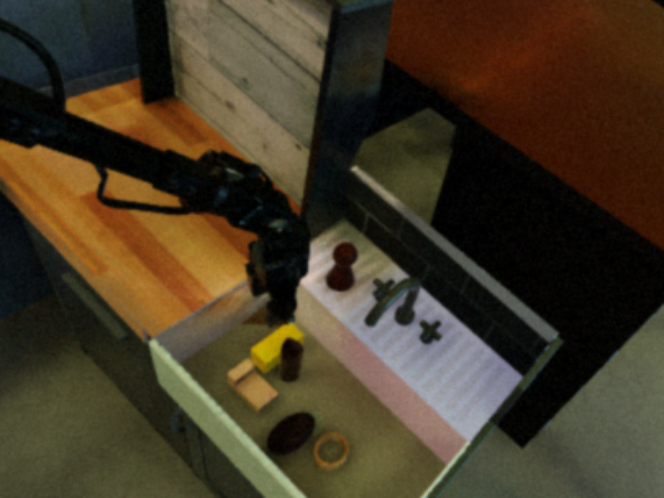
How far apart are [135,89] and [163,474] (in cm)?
66.9

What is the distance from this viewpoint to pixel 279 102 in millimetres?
753

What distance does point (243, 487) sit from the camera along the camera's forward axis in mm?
907

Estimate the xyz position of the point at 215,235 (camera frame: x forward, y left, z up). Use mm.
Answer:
(813, 130, 22)

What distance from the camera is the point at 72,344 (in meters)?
1.308

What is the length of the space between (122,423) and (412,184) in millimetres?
888

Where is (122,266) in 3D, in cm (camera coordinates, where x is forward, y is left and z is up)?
(77.6, 22.2, -1.6)

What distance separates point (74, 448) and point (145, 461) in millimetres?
115

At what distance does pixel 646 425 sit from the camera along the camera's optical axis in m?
1.230

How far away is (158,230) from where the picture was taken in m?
0.811

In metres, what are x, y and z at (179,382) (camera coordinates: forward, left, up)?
(0.716, 0.147, -0.144)

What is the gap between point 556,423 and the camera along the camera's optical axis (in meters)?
1.229

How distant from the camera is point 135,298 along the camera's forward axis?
2.463 ft

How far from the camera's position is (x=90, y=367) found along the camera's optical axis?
1.281 m

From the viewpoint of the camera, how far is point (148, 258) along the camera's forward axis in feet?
2.576
